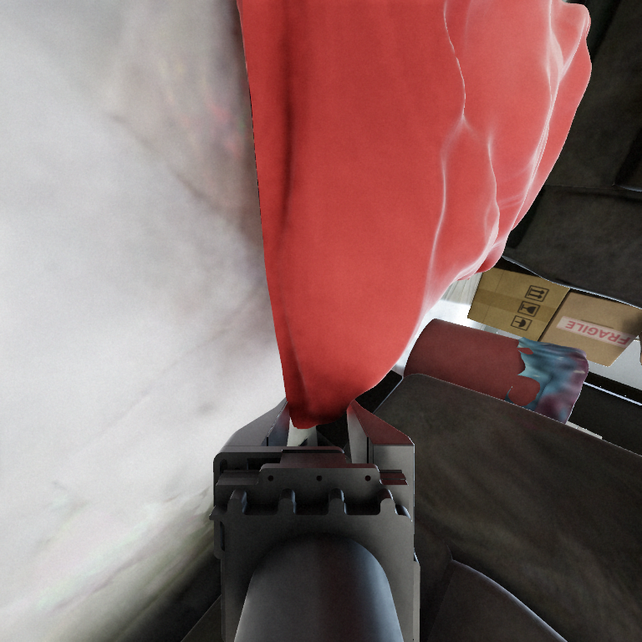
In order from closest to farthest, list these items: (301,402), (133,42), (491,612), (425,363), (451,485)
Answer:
(133,42) < (301,402) < (491,612) < (451,485) < (425,363)

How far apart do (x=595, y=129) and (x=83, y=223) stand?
2.893 feet

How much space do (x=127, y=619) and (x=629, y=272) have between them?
105.1cm

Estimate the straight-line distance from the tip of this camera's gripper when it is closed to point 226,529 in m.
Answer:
0.109

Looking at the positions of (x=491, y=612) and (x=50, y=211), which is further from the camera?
(x=491, y=612)

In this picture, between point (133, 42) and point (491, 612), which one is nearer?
point (133, 42)

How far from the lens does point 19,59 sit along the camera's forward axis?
0.300ft

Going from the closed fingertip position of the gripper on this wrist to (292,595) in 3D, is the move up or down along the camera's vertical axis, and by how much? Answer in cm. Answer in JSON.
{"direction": "down", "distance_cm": 1.9}

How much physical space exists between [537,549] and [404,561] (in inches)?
10.26

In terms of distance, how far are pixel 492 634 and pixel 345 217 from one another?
0.333 m

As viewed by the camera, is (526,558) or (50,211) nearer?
(50,211)

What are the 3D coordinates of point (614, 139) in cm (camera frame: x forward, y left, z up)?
(50.9, -61.0, 37.7)

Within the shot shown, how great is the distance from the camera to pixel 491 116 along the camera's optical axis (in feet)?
0.477

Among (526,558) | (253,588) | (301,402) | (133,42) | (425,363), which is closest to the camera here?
(253,588)

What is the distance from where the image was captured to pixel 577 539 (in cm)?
24.4

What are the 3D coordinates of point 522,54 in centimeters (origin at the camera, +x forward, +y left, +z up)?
(15.9, -13.0, 17.3)

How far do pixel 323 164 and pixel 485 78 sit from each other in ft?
0.389

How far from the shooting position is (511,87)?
0.500 feet

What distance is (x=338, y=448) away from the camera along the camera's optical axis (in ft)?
0.380

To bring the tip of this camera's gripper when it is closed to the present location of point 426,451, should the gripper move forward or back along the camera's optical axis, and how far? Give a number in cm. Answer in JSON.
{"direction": "forward", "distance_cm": 13.1}

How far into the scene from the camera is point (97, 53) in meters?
0.104

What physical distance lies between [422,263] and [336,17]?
0.336 ft

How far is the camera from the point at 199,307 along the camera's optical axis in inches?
6.99

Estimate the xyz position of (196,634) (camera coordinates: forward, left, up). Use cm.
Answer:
(22.6, 11.5, -28.9)

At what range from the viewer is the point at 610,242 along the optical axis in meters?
0.566

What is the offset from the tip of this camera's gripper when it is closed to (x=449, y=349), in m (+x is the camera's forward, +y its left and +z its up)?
(0.378, -0.302, -0.001)

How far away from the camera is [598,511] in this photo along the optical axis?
0.865ft
